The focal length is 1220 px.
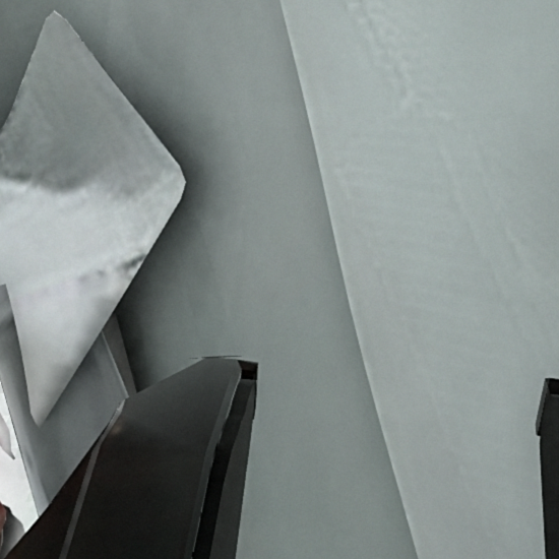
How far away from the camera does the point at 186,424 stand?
83mm

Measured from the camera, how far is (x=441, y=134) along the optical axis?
0.16m

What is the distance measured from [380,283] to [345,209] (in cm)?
1.1

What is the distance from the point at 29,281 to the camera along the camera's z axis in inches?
6.45

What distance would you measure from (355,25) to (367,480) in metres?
0.06

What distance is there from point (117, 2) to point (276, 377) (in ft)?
0.19

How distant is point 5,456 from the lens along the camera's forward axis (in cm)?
16.6

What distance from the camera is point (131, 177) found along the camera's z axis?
164 mm

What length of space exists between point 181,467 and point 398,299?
0.300ft

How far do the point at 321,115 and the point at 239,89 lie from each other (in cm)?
1.4

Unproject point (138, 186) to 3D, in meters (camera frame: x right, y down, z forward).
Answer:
(-0.019, -0.013, 0.165)

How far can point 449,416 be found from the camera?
0.16 metres

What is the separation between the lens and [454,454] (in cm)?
16.5

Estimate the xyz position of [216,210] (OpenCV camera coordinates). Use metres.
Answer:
(-0.009, -0.010, 0.176)

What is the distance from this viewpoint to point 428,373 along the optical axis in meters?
0.16

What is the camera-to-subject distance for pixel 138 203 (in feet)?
0.54

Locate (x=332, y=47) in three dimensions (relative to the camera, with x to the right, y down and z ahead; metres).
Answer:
(0.007, -0.031, 0.160)

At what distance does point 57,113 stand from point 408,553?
0.08m
